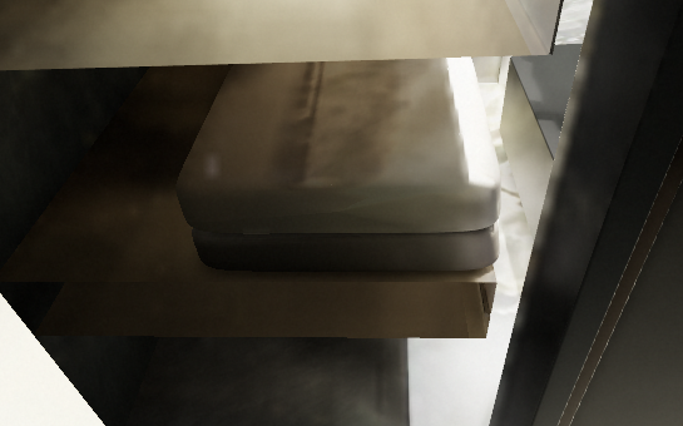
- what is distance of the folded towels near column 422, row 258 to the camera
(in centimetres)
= 53.4
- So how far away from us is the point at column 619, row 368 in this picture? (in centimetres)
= 50.1
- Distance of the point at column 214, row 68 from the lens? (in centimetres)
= 94.3
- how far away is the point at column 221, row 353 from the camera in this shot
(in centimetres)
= 96.5
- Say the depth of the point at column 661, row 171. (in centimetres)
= 30.6
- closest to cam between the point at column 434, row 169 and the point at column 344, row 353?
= point at column 434, row 169
